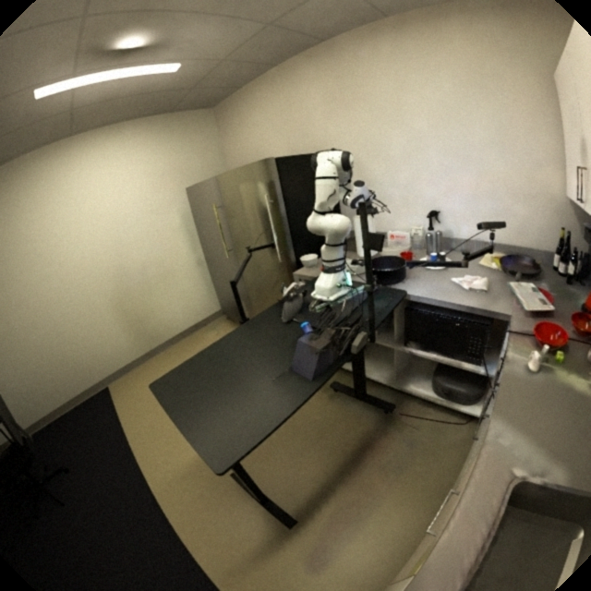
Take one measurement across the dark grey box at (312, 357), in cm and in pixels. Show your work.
Actual span ≈ 15.5 cm
Endpoints: (304, 377), (321, 337)
Span in the image = √((321 - 304)² + (377 - 337)²) = 43 px
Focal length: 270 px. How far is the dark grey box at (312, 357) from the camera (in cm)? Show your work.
Distance = focal length × actual span / span in the image = 270 × 15.5 / 43 = 97.3 cm
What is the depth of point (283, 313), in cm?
128.6
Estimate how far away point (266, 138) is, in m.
2.562
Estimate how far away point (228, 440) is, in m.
0.732
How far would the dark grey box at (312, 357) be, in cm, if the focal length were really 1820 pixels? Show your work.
Distance = focal length × actual span / span in the image = 1820 × 15.5 / 43 = 656.0 cm
